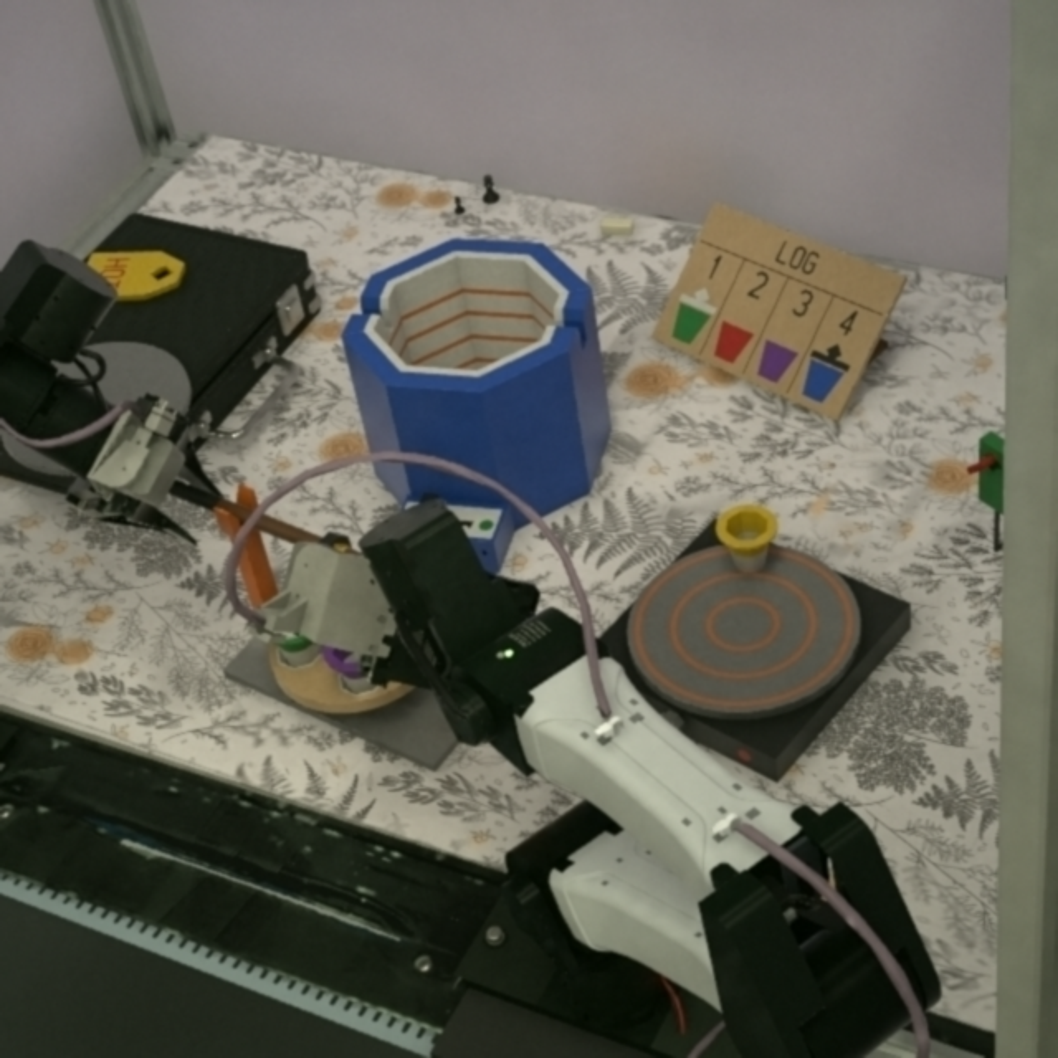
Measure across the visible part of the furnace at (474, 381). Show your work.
Actual size ≈ 19.6 cm
Edge pixels: (357, 398), (602, 363)
Apparent size = sqrt((602 - 357)^2 + (398 - 363)^2) = 247 px
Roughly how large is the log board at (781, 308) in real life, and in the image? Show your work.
Actual size ≈ 18.4 cm
Edge pixels: (684, 265), (881, 353)
Apparent size = sqrt((881 - 684)^2 + (353 - 265)^2) = 216 px
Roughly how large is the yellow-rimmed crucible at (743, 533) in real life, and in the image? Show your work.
Actual size ≈ 4.3 cm
Edge pixels: (733, 560), (755, 506)
Apparent size = sqrt((755 - 733)^2 + (560 - 506)^2) = 58 px
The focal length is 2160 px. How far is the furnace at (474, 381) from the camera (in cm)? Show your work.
Depth = focal length * actual size / apparent size = 2160 * 19.6 / 247 = 171.4 cm
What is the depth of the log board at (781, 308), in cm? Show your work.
Depth = focal length * actual size / apparent size = 2160 * 18.4 / 216 = 184.0 cm
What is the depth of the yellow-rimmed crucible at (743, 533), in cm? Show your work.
Depth = focal length * actual size / apparent size = 2160 * 4.3 / 58 = 160.1 cm
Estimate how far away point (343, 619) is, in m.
1.335
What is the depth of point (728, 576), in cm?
160.2
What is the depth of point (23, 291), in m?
1.455
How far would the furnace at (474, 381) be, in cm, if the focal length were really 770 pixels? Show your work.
Depth = focal length * actual size / apparent size = 770 * 19.6 / 247 = 61.1 cm
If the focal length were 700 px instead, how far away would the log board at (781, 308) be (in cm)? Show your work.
Depth = focal length * actual size / apparent size = 700 * 18.4 / 216 = 59.6 cm
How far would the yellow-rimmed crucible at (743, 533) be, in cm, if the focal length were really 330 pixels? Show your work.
Depth = focal length * actual size / apparent size = 330 * 4.3 / 58 = 24.5 cm
